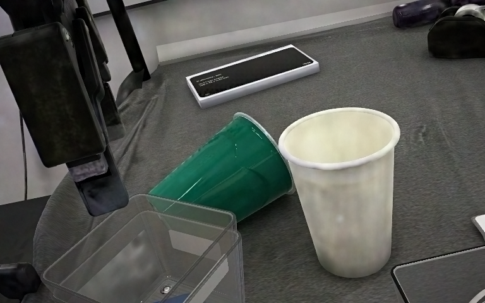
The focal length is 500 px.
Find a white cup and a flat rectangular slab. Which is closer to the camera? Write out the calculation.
White cup: at (341, 159), depth ≈ 42.5 cm
Flat rectangular slab: at (231, 74), depth ≈ 81.5 cm
Comparison: 42.5 < 81.5
Closer to the camera: white cup
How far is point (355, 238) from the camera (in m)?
0.377
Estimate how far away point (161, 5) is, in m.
0.955
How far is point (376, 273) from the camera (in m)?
0.402
